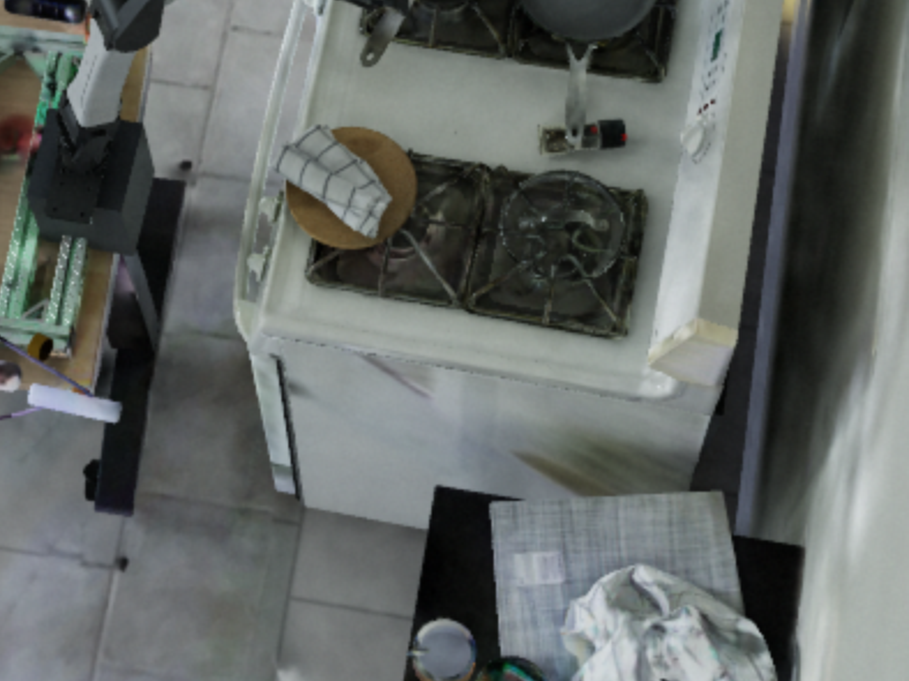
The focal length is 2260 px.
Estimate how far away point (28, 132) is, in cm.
344.3
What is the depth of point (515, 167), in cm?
316.2
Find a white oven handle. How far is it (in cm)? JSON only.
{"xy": [271, 118], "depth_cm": 336.7}
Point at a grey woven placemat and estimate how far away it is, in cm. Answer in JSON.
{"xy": [552, 532], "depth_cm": 311.3}
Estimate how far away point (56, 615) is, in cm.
389.3
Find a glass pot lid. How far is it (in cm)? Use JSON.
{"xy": [554, 238], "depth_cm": 305.3}
